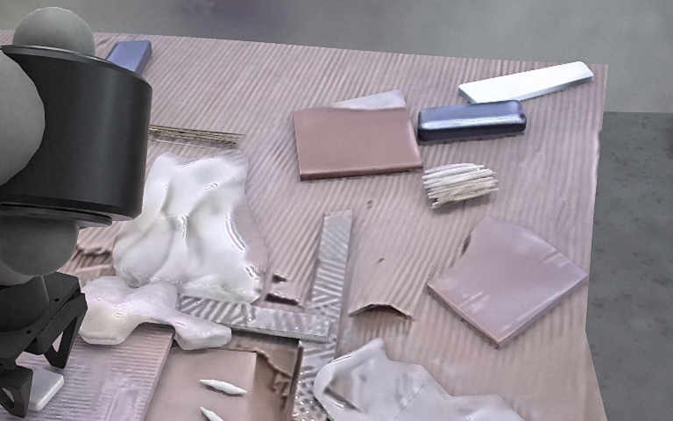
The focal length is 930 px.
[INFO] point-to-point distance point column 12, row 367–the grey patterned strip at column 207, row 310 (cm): 23.3
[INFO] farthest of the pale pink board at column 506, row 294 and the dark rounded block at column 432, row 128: dark rounded block
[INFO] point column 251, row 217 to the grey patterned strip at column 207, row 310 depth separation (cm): 14.2
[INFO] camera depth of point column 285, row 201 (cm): 111.5
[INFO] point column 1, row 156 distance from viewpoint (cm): 35.9
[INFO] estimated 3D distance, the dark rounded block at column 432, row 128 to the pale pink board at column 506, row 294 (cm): 32.1
